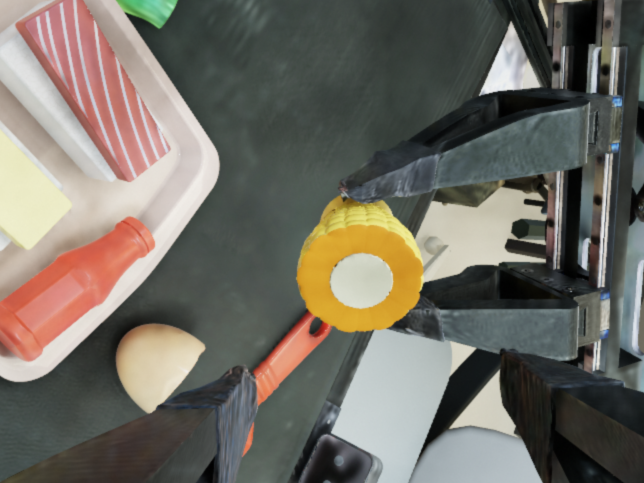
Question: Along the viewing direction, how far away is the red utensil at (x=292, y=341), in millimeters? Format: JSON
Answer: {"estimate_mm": 425}

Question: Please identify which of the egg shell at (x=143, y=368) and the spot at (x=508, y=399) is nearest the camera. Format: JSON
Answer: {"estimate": "spot at (x=508, y=399)"}

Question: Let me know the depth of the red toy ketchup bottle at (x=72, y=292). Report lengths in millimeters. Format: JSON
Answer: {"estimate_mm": 282}

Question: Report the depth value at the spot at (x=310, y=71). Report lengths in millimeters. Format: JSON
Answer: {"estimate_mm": 405}

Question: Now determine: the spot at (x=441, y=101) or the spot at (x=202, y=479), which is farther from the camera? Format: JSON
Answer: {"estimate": "spot at (x=441, y=101)"}

